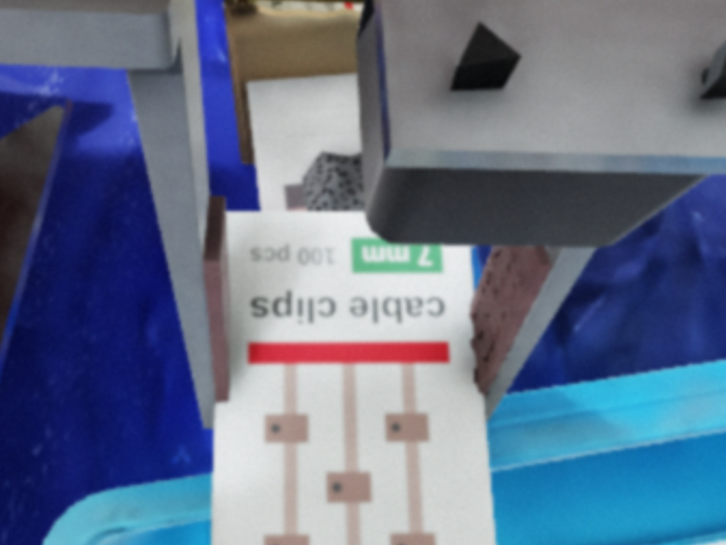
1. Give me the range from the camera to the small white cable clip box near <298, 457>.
Approximately 13.0 cm.
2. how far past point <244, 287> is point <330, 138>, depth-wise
Roughly 23.3 cm.
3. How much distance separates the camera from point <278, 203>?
Close to 35.7 cm.
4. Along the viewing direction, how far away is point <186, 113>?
Around 8.1 cm.
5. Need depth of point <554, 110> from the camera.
I'd estimate 3.8 cm.
